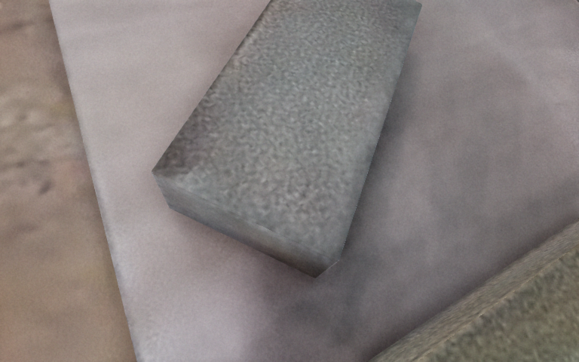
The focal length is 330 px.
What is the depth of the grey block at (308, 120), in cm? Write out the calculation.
Real span ≈ 5.4 cm
Edge pixels: (208, 88), (377, 143)
Span in pixels = √((377 − 208)² + (143 − 88)²) = 178 px
Distance = focal length × real span ÷ span in pixels = 330 × 5.4 ÷ 178 = 10.0 cm
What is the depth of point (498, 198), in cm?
13.2
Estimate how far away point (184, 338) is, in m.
0.094
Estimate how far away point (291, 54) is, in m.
0.112
